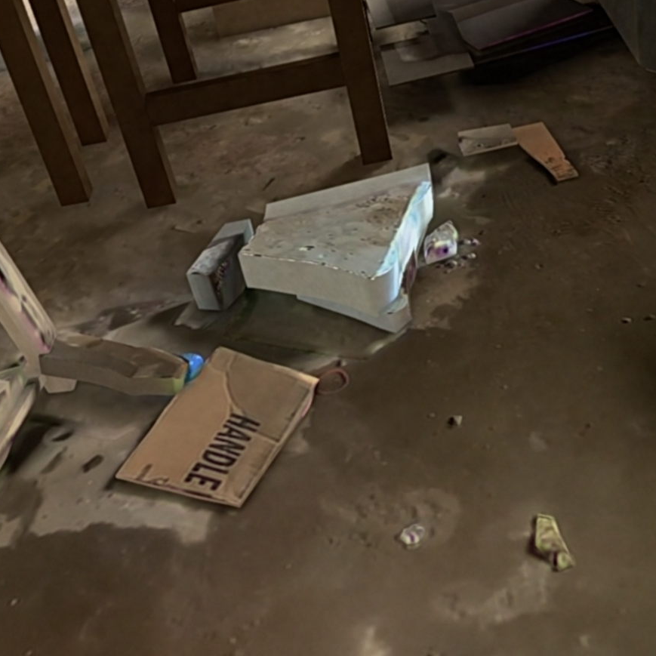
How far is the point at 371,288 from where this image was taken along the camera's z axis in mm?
1133

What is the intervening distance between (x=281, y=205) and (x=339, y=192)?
0.223 ft

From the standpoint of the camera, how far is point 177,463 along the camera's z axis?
1053mm

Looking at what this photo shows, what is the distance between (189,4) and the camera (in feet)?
5.831

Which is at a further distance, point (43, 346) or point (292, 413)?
point (43, 346)

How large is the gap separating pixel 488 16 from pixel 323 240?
71.0 centimetres

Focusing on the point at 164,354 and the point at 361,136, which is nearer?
the point at 164,354

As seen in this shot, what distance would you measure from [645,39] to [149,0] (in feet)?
2.592

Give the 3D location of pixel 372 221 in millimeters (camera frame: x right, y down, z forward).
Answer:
(48, -116, 1218)

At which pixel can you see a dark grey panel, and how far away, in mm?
(566, 9), 1695 mm

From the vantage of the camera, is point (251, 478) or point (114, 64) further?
point (114, 64)

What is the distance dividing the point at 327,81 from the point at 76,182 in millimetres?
382

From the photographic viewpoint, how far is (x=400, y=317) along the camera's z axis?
115.8 centimetres

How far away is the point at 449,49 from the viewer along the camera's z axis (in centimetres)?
161.0

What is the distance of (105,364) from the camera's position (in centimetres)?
112.7

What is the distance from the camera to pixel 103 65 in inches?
54.43

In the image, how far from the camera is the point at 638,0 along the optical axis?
1.362 m

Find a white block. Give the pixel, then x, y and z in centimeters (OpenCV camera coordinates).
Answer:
(378, 235), at (5.4, -9.8, 119.5)

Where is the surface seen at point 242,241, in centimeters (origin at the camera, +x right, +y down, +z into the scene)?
(-9.8, -9.9, 128.1)
